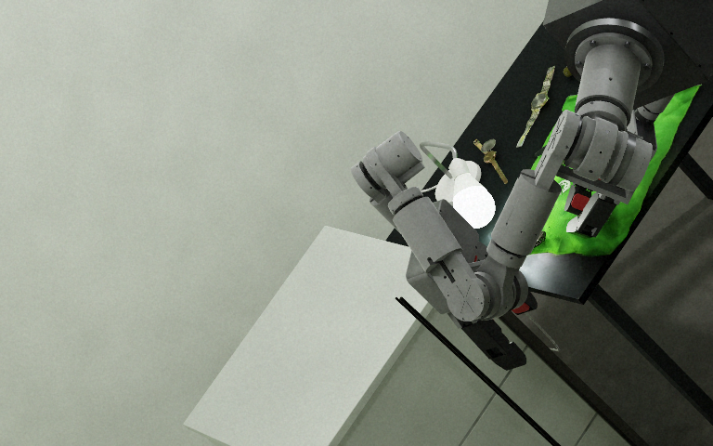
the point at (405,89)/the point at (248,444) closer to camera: the point at (248,444)
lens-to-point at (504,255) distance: 3.5 m
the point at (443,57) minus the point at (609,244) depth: 1.1 m
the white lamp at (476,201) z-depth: 4.4 m
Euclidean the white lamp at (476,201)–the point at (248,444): 0.7 m
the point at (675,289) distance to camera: 5.1 m
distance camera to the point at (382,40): 5.2 m
